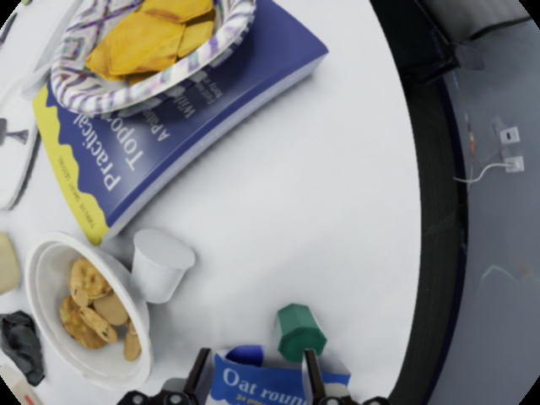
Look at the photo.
Query: Which is at a greater distance from the camera, pixel (431, 164) or the oval snack at (107, 331)?
Result: pixel (431, 164)
Query: Which is at a greater distance from the camera, pixel (491, 310) or the white bowl at (99, 364)?
Result: pixel (491, 310)
Query: Which is at a greater distance from the camera, the corn chip at (153, 39) or the green block at (292, 326)?
Result: the green block
Query: Which is at a greater distance from the camera, the small white cup at (159, 266) or pixel (284, 201)?
Result: pixel (284, 201)
